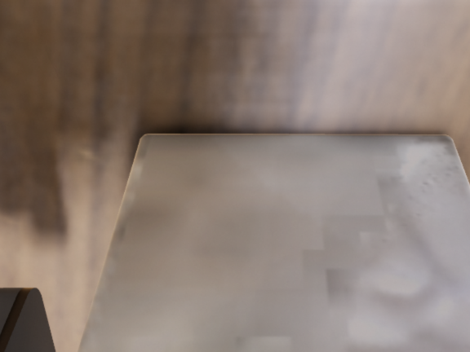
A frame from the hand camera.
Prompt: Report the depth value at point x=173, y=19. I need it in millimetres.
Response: 117 mm.

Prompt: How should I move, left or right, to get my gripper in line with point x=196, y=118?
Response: Left.

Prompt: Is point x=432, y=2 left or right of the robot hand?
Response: Right.

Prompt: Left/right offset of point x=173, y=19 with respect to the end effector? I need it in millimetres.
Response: 22 mm left.

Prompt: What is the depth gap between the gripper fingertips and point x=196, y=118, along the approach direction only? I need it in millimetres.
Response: 18 mm.

